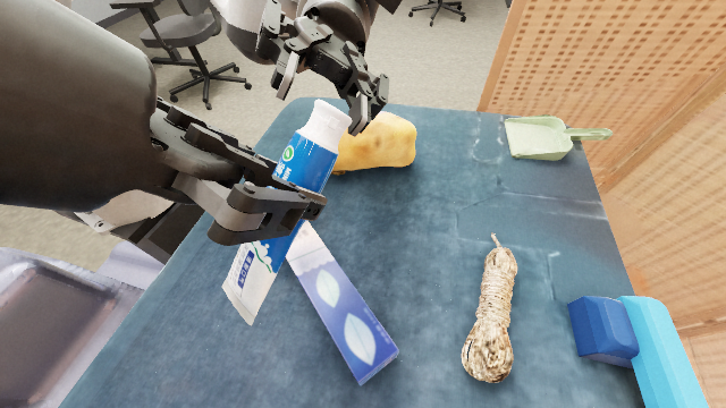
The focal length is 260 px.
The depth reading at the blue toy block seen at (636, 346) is 28 cm.
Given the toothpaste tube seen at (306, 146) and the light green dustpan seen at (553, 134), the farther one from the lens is the light green dustpan.
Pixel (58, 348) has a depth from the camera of 47 cm.
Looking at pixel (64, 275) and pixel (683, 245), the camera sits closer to pixel (64, 275).
